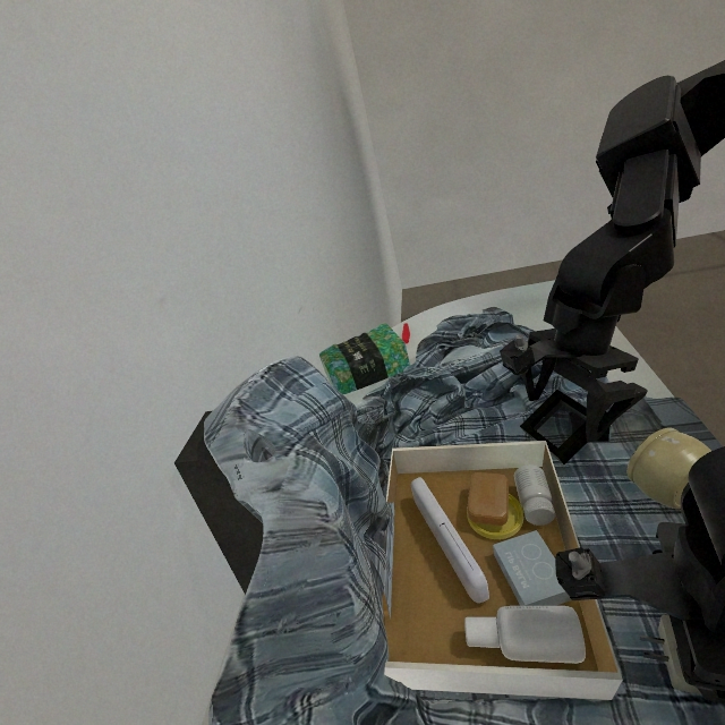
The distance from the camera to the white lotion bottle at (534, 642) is 340 mm.
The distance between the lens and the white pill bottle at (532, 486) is 461 mm.
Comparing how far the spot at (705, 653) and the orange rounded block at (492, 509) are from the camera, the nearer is the spot at (705, 653).
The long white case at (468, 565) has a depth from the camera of 398 mm.
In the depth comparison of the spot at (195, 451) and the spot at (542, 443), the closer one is the spot at (195, 451).
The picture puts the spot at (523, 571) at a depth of 403 mm.
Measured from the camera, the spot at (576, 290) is 455 mm away.
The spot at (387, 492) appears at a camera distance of 489 mm.
